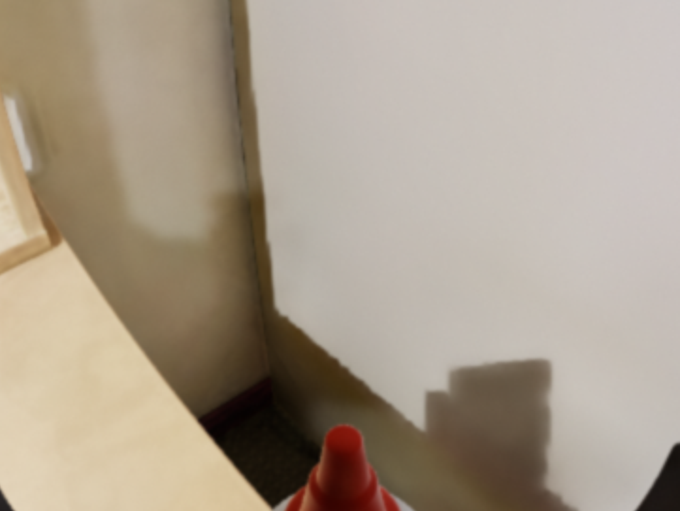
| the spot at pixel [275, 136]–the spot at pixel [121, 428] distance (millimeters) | 534 |
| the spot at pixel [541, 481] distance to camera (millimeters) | 571 |
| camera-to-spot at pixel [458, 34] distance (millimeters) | 426 |
